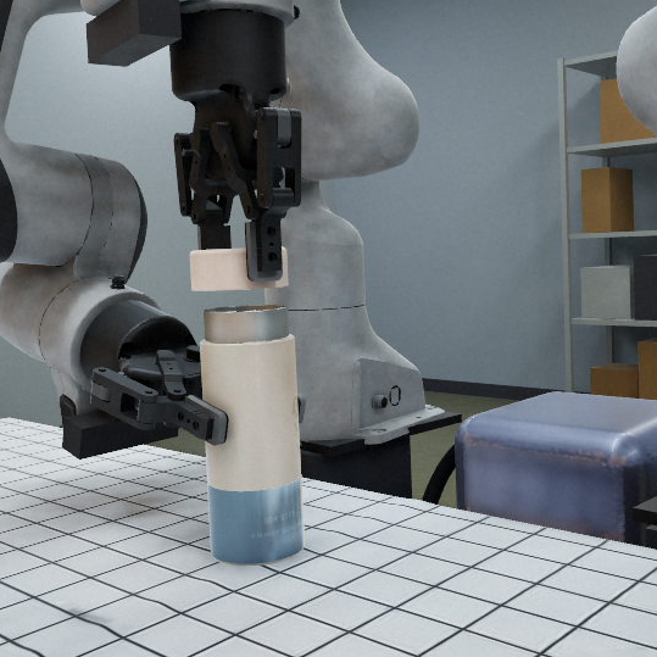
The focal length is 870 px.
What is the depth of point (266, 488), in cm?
56.8
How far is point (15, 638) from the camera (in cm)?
47.7
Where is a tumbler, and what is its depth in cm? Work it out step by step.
Position in the image: (273, 483)
Edge pixels: (245, 306), (259, 565)
Size in the image = √((259 − 245)² + (565 − 306)²) = 259 px
Physical size ≈ 16.9 cm
Depth = focal length × physical size / size in the image = 870 × 16.9 / 259 = 56.8 cm
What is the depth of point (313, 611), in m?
0.497
